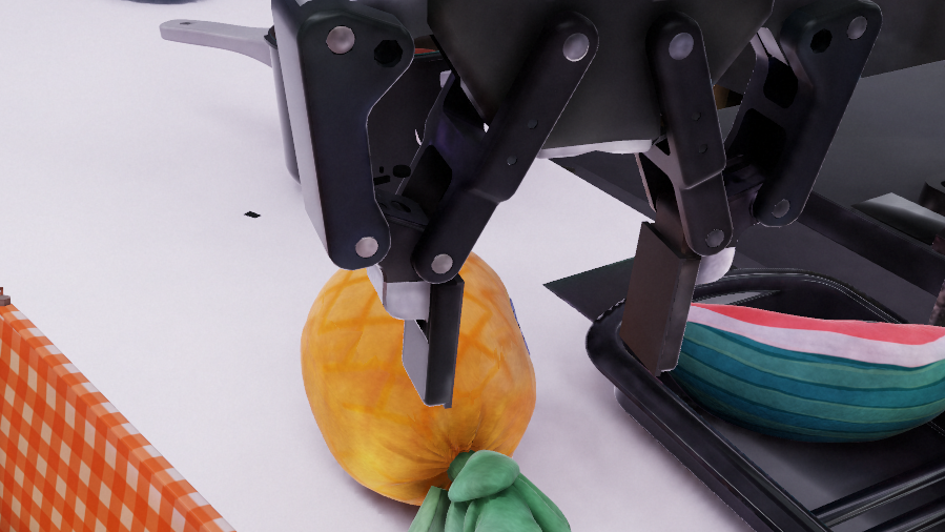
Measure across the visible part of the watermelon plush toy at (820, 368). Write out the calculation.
Real size ≈ 5.1 cm
Edges: (813, 442), (825, 319)
Size in pixels = √((825 - 813)² + (442 - 319)²) = 124 px
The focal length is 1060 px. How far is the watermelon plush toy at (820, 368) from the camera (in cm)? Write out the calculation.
Depth = focal length × real size / size in pixels = 1060 × 5.1 / 124 = 43.6 cm
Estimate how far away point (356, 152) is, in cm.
22.1
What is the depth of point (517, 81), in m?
0.23
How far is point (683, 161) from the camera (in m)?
0.25
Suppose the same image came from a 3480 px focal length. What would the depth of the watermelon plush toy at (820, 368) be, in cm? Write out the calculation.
Depth = focal length × real size / size in pixels = 3480 × 5.1 / 124 = 143.1 cm
